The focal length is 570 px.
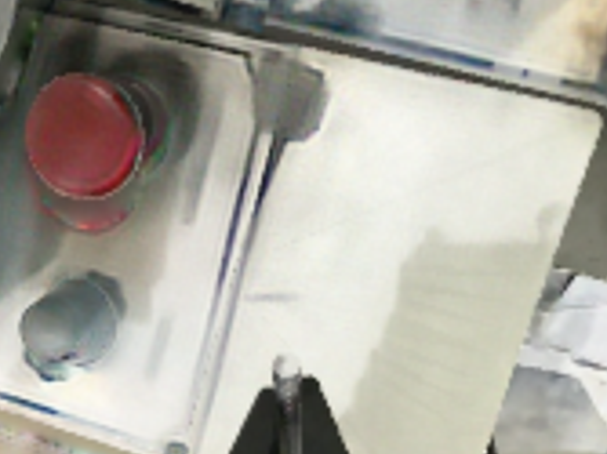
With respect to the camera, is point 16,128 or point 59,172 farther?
point 16,128

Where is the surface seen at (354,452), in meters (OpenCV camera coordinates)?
(0.017, 0.078, 0.186)

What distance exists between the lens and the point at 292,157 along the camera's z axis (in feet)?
0.63

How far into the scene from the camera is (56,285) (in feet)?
0.66

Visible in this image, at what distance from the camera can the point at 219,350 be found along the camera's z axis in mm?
195

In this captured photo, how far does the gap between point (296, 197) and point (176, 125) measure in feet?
0.15

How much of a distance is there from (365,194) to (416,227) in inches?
0.76

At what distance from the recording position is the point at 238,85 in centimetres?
19.4

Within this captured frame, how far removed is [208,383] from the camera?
0.20m

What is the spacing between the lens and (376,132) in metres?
0.19

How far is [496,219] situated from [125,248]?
0.406 feet

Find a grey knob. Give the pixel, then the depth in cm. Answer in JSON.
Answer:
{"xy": [70, 321], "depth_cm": 18.4}

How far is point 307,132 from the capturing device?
0.628 feet

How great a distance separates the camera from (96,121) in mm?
175

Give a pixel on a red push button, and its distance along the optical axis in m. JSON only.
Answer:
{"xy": [107, 132], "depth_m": 0.175}

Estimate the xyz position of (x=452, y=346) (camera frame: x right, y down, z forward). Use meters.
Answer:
(0.048, 0.040, 0.182)
